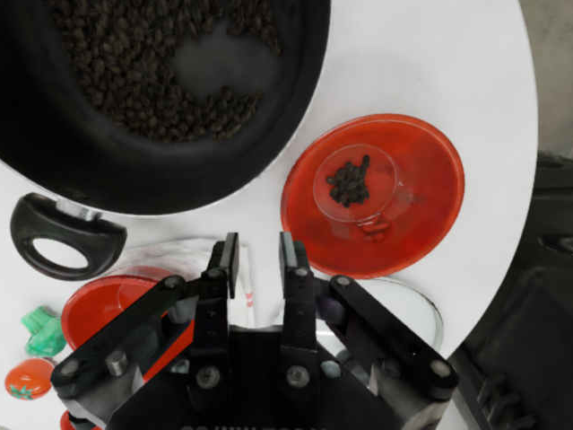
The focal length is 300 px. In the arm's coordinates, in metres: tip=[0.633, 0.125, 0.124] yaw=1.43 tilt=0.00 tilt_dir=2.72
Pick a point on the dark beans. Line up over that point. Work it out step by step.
Dark beans: pixel (191, 31)
Going straight down, the gripper lands at: (260, 168)
Gap right in the image ≈ -0.057 m
Gap up in the image ≈ 0.121 m
Image right, in the arm's axes = (cos(yaw), sin(yaw)) = (cos(1.43), sin(1.43)) = (0.140, 0.990)
Image up, in the arm's axes = (-sin(yaw), cos(yaw)) = (-0.990, 0.140)
Move = gap right · image right + gap up · image up = -0.057 · (0.140, 0.990) + 0.121 · (-0.990, 0.140) = (-0.128, -0.039) m
Target = tip + move = (0.633, 0.125) + (-0.128, -0.039) = (0.505, 0.086) m
Distance to move = √((-0.128)² + (-0.039)²) = 0.134 m
Lined up to begin with (within 0.02 m)? 0.134 ≥ 0.02, so no
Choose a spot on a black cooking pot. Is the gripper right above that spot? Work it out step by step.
Black cooking pot: pixel (4, 83)
Going straight down, the gripper lands at: (260, 168)
Gap right in the image ≈ -0.192 m
Gap up in the image ≈ 0.085 m
Image right, in the arm's axes = (cos(yaw), sin(yaw)) = (cos(1.43), sin(1.43)) = (0.140, 0.990)
Image up, in the arm's axes = (-sin(yaw), cos(yaw)) = (-0.990, 0.140)
Move = gap right · image right + gap up · image up = -0.192 · (0.140, 0.990) + 0.085 · (-0.990, 0.140) = (-0.111, -0.178) m
Target = tip + move = (0.633, 0.125) + (-0.111, -0.178) = (0.522, -0.053) m
Distance to move = √((-0.111)² + (-0.178)²) = 0.210 m
Lined up (within 0.02 m)? 0.210 ≥ 0.02, so no
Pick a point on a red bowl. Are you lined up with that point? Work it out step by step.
Red bowl: pixel (402, 195)
Going straight down, the gripper lands at: (260, 168)
Gap right in the image ≈ 0.149 m
Gap up in the image ≈ -0.025 m
Image right, in the arm's axes = (cos(yaw), sin(yaw)) = (cos(1.43), sin(1.43)) = (0.140, 0.990)
Image up, in the arm's axes = (-sin(yaw), cos(yaw)) = (-0.990, 0.140)
Move = gap right · image right + gap up · image up = 0.149 · (0.140, 0.990) + (-0.025) · (-0.990, 0.140) = (0.046, 0.144) m
Target = tip + move = (0.633, 0.125) + (0.046, 0.144) = (0.679, 0.269) m
Distance to move = √(0.046² + 0.144²) = 0.151 m
Lined up (within 0.02 m)? 0.151 ≥ 0.02, so no
